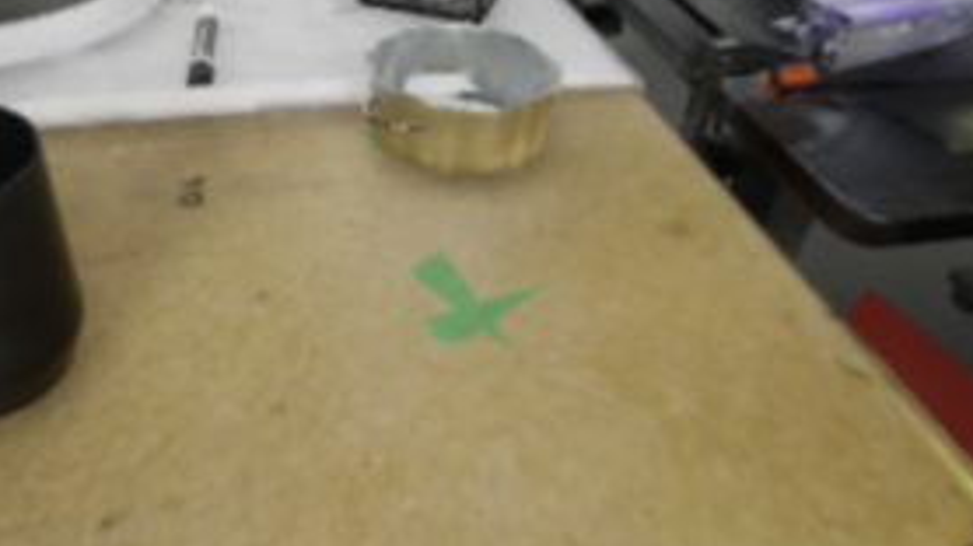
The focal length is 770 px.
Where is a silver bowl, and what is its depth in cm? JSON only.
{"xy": [470, 127], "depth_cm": 43.7}
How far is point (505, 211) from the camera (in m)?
0.44
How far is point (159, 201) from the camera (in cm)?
42.8
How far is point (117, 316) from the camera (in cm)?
35.6
